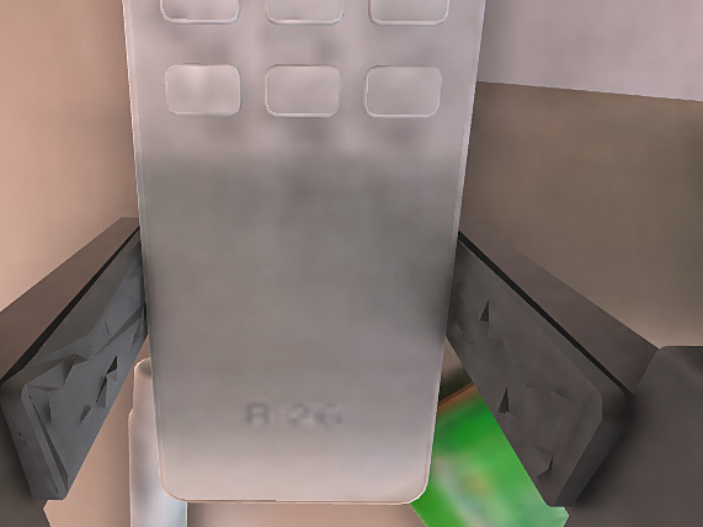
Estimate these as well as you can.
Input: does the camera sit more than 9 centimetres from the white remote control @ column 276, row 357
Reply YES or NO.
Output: NO
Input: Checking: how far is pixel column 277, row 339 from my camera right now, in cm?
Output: ~5.9 centimetres
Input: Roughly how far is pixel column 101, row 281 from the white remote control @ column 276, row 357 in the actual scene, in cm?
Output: ~2.8 centimetres
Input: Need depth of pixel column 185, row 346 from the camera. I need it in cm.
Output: ~5.7 centimetres
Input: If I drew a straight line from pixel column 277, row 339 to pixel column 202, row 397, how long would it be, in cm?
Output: ~1.6 centimetres
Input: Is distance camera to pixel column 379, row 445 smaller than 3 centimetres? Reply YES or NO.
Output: NO
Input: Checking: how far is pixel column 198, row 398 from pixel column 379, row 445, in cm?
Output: ~3.1 centimetres
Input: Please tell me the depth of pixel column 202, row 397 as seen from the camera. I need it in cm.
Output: ~5.9 centimetres
